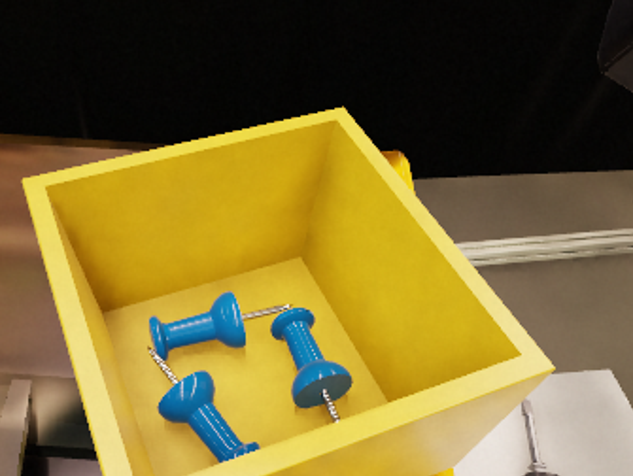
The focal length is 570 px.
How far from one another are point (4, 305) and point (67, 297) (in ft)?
0.144

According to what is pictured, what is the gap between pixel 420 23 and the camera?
1.271 meters

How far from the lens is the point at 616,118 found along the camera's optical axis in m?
1.589

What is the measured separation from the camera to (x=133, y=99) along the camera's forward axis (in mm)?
1191

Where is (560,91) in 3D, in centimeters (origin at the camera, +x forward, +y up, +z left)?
(149.4, 31.9, -53.5)

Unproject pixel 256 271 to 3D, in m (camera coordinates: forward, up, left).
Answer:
(0.097, -0.006, 0.011)

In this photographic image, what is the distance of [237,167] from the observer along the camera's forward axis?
0.082 meters

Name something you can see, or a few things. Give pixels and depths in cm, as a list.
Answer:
- blue push pin (312, 363): 7.9 cm

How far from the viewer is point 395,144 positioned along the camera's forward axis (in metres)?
1.494

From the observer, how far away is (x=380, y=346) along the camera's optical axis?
8.4 centimetres

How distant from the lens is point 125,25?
1081 mm

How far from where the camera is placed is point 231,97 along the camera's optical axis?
1282 millimetres

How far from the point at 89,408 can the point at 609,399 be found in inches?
20.03
